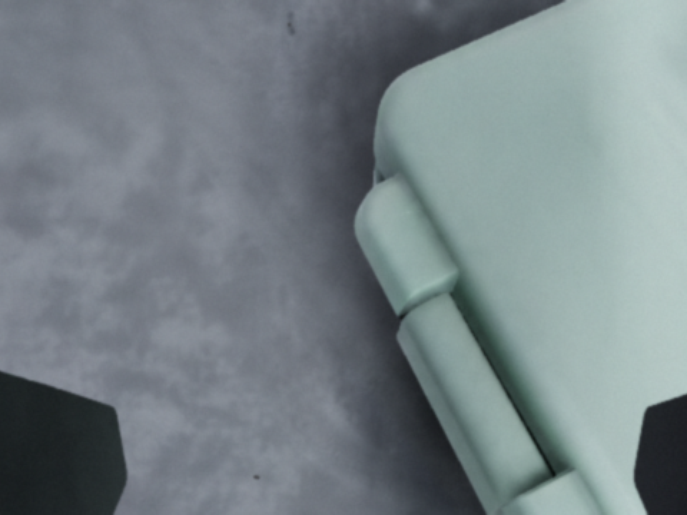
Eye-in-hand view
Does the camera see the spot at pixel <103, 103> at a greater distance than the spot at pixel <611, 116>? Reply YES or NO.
YES
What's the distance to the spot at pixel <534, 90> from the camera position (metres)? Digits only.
0.308
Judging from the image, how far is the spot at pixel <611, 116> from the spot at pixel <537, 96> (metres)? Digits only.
0.030
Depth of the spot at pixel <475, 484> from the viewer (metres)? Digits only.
0.293
